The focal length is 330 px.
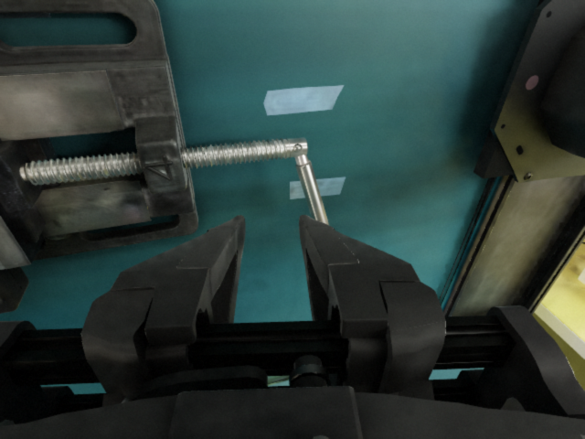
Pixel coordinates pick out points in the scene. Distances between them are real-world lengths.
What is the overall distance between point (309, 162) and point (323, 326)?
149mm

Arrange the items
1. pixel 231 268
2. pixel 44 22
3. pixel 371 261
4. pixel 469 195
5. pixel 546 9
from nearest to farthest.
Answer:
1. pixel 371 261
2. pixel 231 268
3. pixel 44 22
4. pixel 546 9
5. pixel 469 195

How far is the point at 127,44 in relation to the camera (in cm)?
19.1

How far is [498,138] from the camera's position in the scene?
282 mm

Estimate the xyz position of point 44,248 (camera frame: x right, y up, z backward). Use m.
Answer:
(-0.181, -0.021, -0.243)

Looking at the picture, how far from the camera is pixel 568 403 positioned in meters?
0.07

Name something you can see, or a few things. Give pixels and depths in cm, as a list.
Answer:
- bench vise (40, 75): 16.7 cm

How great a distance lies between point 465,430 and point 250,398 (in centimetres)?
4.0

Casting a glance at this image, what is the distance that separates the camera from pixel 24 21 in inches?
6.95

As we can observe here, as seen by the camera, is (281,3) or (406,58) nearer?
(281,3)

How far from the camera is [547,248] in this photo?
1.572 ft

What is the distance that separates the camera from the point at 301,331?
0.09 meters

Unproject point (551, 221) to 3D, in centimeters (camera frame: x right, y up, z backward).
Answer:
(34.5, -0.3, -44.3)

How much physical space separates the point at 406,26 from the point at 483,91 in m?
0.10

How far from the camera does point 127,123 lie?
0.19m

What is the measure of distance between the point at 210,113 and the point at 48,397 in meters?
0.18

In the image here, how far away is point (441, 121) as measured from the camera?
0.954 feet
